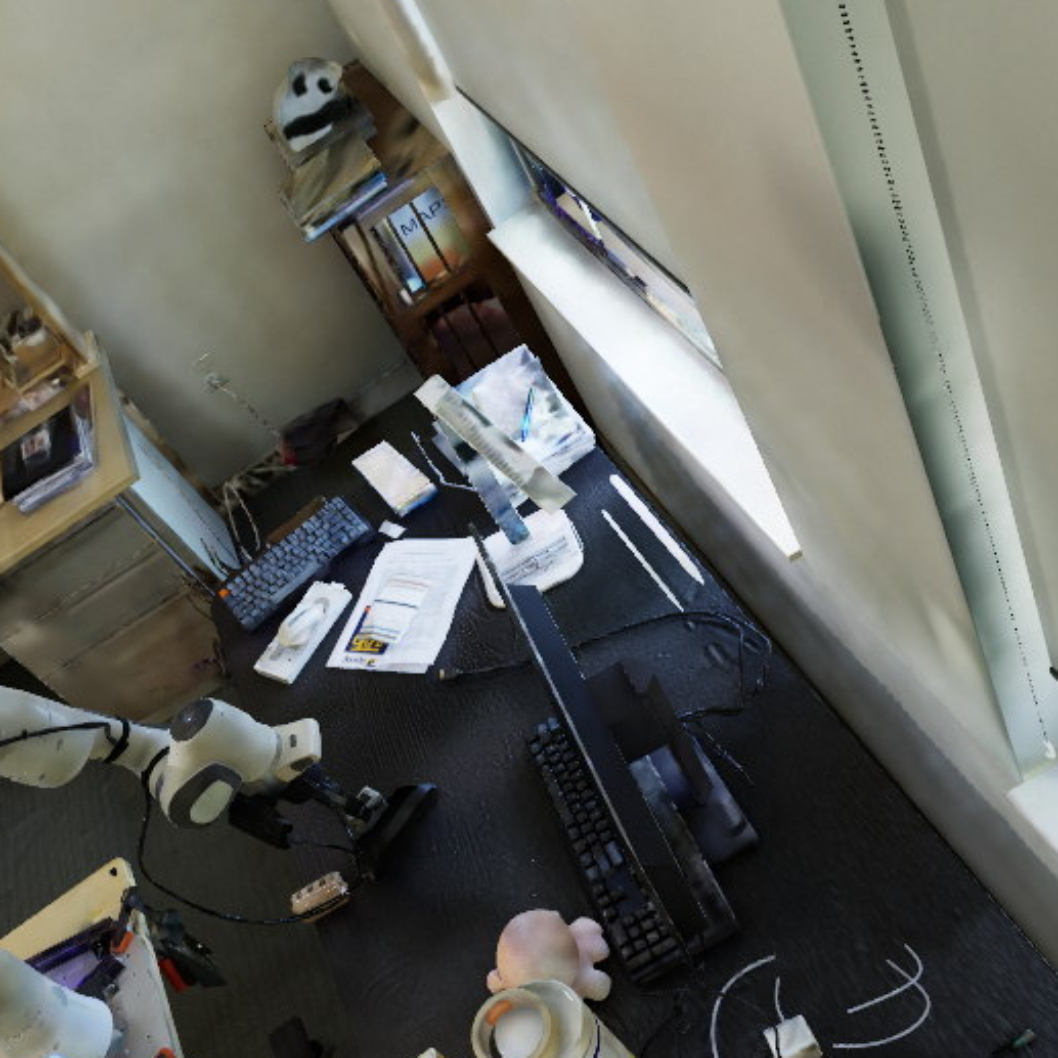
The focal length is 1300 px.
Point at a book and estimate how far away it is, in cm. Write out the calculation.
Location: (310, 183)
Edges: (288, 202), (368, 147)
Apparent size = √((368 − 288)² + (202 − 147)²) = 97 px
Actual size ≈ 21.2 cm
Distance from the camera = focal length × actual size ÷ apparent size = 1300 × 21.2 ÷ 97 = 284.1 cm
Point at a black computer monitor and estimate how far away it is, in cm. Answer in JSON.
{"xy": [621, 727], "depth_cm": 161.5}
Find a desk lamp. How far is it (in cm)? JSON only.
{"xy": [490, 445], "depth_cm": 188.6}
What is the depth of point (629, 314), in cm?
244.5
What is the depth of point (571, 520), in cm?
225.0
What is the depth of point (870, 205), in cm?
99.5
